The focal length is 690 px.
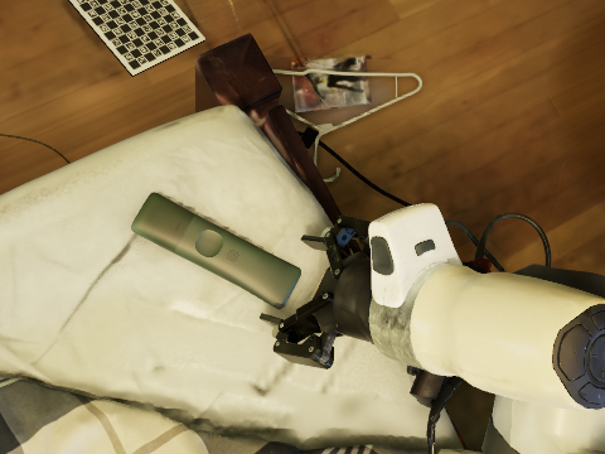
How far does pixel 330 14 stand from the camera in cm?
154.4

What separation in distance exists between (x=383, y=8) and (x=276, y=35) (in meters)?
0.257

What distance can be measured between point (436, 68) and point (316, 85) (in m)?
0.279

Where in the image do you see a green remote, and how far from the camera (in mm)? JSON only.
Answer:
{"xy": [194, 231], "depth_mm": 733}

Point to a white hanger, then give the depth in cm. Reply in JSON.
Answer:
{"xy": [325, 130], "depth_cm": 146.6}

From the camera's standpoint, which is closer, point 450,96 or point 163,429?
point 163,429

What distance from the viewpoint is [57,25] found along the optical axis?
1.443 meters

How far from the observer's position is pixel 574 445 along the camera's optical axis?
0.509m

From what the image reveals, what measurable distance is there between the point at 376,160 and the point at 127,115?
1.732 feet

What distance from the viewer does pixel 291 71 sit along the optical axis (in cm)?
147.9

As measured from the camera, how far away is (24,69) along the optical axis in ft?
4.630

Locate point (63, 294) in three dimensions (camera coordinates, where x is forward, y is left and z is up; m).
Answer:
(0.722, 0.251, -0.071)

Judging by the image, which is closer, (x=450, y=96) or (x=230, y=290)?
(x=230, y=290)

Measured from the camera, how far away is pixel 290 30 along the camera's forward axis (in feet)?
4.988

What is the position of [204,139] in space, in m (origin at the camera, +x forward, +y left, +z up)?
(0.790, 0.112, 0.100)

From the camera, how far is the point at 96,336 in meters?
0.712

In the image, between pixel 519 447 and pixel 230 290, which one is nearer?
pixel 519 447

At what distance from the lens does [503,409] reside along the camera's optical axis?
1.802 feet

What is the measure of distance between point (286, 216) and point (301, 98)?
2.462 ft
